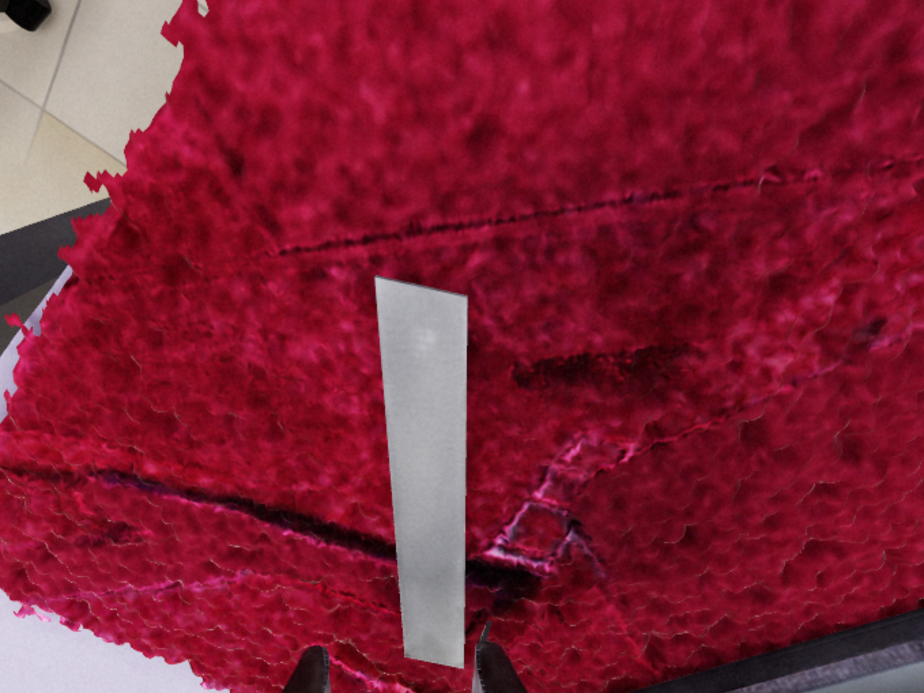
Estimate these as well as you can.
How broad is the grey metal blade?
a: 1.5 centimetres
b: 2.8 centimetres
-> a
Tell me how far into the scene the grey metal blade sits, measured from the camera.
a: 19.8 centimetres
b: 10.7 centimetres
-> b
